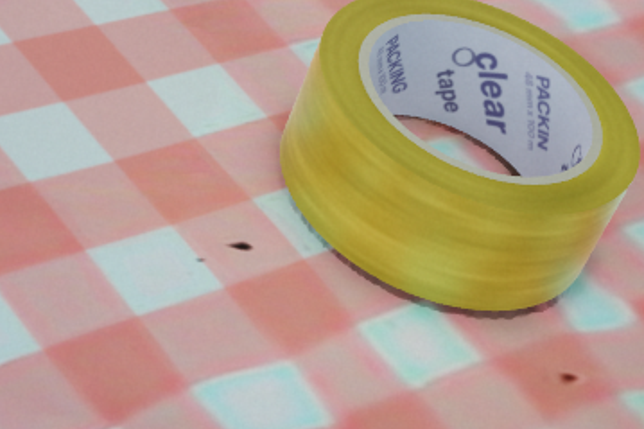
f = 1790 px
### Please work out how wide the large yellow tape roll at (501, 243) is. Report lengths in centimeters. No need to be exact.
Approx. 10 cm.

